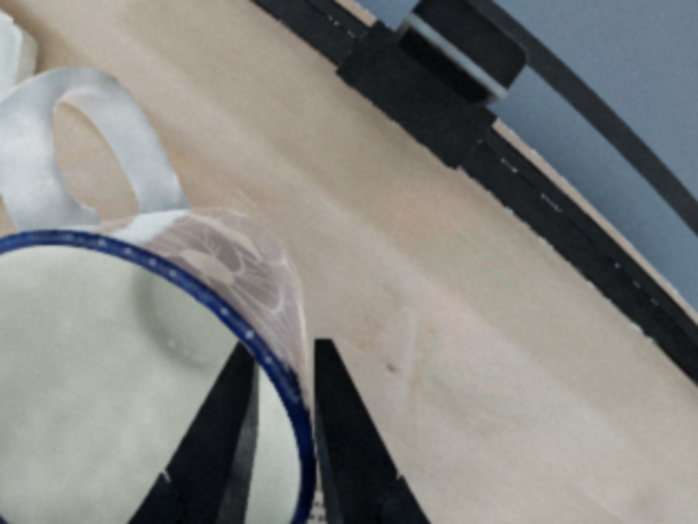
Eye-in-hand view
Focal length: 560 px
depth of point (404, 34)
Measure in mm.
about 180 millimeters
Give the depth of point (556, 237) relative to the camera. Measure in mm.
about 219 millimeters
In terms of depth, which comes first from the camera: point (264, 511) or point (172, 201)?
point (264, 511)
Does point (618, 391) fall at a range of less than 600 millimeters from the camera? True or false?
true
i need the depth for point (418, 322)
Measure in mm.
about 251 millimeters
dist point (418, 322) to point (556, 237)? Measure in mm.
about 72 millimeters
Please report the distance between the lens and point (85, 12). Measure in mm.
about 220 millimeters
